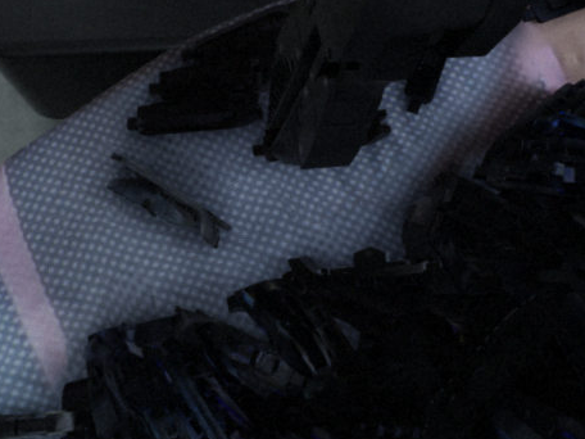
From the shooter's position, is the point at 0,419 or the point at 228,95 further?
the point at 228,95

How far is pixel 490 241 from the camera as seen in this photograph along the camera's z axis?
317mm

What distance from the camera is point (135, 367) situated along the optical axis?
315 millimetres

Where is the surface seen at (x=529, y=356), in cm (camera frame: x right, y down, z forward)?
(9.1, 5.2, 25.0)

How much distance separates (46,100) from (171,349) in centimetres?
85.9

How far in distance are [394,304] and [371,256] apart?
2.8cm

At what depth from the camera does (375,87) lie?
25.5 cm

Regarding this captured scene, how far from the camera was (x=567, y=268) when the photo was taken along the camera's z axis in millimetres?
292

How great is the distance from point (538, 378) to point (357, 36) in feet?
0.496

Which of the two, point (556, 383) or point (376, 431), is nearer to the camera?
point (556, 383)

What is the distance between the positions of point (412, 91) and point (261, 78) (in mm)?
87

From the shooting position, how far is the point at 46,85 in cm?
100.9

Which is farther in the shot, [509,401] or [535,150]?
[535,150]

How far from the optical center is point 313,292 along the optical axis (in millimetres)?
312

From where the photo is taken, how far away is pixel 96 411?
30.0 centimetres

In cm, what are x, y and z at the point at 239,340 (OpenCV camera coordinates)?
(-2.5, 5.7, 30.2)

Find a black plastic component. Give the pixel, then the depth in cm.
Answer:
(159, 333), 32.5 cm

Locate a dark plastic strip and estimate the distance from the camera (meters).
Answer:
[209, 218], 0.340 meters

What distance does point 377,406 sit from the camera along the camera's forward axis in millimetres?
294
